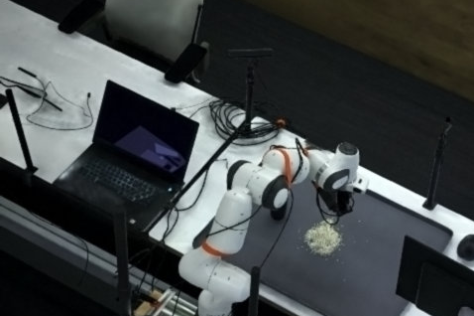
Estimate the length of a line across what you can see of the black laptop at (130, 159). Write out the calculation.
Actual size ≈ 45.5 cm
Opposite edges: (103, 212), (159, 104)
Apparent size = √((159 − 103)² + (212 − 104)²) = 122 px
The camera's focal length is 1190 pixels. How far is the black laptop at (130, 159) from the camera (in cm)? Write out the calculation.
Depth = focal length × actual size / apparent size = 1190 × 45.5 / 122 = 443.8 cm
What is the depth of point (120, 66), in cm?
498.6
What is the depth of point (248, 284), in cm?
382.9
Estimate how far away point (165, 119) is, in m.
4.494
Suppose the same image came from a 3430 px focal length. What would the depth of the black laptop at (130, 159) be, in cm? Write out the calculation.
Depth = focal length × actual size / apparent size = 3430 × 45.5 / 122 = 1279.2 cm
